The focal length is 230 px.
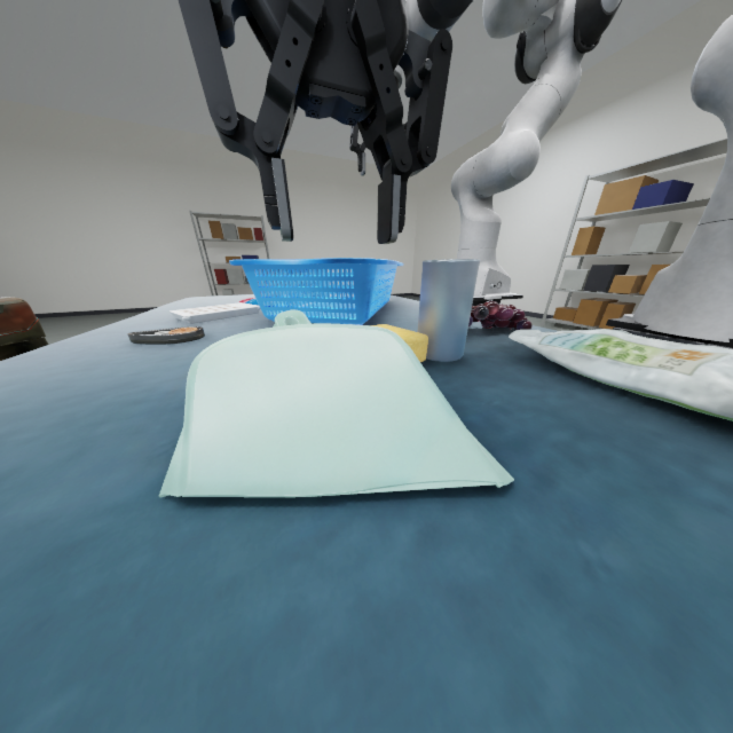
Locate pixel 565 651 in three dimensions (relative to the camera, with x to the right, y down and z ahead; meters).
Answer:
(0.052, 0.074, 0.059)

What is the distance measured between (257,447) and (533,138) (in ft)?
2.69

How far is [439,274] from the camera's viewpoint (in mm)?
210

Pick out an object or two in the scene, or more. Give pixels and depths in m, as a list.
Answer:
- cup (454, 275): 0.205 m
- light green dustpan (281, 438): 0.105 m
- white printed packet (238, 308): 0.477 m
- blue basket (368, 278): 0.340 m
- white snack packet (688, 378): 0.140 m
- dark red grapes (498, 314): 0.308 m

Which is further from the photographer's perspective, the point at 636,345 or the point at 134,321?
the point at 134,321

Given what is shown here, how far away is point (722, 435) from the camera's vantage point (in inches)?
5.25

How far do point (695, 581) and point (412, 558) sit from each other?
0.292 feet

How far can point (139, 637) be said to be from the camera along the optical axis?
0.203 ft

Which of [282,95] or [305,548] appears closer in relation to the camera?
[305,548]

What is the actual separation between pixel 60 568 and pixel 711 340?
1.971ft

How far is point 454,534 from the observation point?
8.5 centimetres

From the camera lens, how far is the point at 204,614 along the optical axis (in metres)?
0.07

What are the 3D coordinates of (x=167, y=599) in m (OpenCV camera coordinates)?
(-0.061, 0.071, 0.069)

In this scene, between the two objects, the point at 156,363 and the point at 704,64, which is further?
the point at 704,64

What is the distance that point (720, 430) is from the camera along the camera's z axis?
13.8 centimetres

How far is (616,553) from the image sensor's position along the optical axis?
3.11 inches

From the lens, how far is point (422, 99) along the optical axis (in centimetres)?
13.9

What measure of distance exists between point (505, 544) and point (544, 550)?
0.01m
